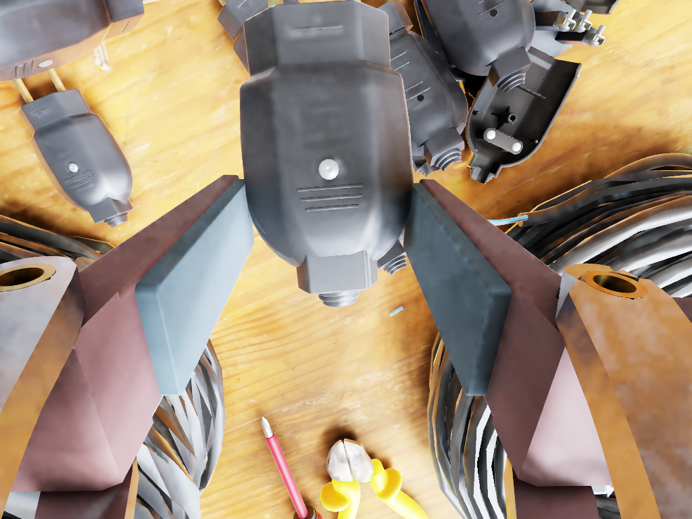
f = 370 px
What depth does the camera see the red screwdriver at (x=294, y=495) at (inches)?
Answer:
11.6 in
I'd like the distance from the camera to the black plug at (x=351, y=211). [inches]
Answer:
3.5 in
What's the distance to the point at (x=386, y=265) from the camera position (inches)?
Answer:
7.6 in
Which is at a greater distance from the camera, the yellow-handled side cutters at (x=332, y=497) or the point at (x=248, y=140)?
Answer:
The yellow-handled side cutters at (x=332, y=497)
